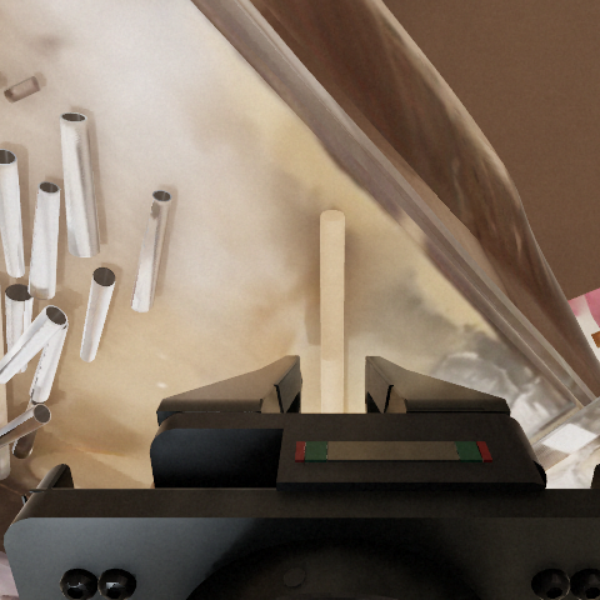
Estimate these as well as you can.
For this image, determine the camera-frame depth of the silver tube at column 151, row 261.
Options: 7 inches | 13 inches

7 inches

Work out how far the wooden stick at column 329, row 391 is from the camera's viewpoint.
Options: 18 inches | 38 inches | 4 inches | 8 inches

8 inches

